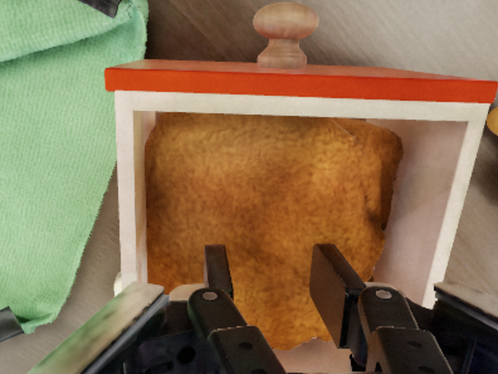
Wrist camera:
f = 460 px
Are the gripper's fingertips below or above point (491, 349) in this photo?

Above.

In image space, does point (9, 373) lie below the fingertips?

Yes.

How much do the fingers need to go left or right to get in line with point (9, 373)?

15.0 centimeters left.

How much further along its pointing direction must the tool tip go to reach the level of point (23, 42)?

Around 5.9 centimeters.

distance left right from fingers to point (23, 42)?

10.0 centimeters left.

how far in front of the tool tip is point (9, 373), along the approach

Around 9.6 centimeters.

